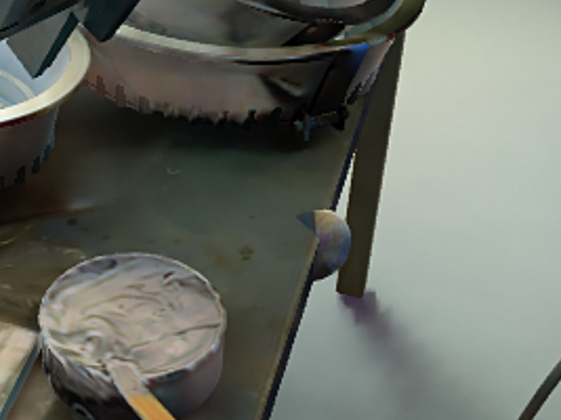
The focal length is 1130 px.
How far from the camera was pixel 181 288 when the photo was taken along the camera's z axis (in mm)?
376

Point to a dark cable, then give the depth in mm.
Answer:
(534, 404), 678 mm

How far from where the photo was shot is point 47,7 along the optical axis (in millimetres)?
248

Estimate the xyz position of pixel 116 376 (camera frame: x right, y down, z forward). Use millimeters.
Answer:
(-49, 50, 338)

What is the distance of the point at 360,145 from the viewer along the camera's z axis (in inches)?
53.75

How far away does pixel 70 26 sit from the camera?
0.33 meters

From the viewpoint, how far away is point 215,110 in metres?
0.46

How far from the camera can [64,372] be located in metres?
0.35

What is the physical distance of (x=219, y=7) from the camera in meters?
0.43

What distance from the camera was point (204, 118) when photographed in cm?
46.2
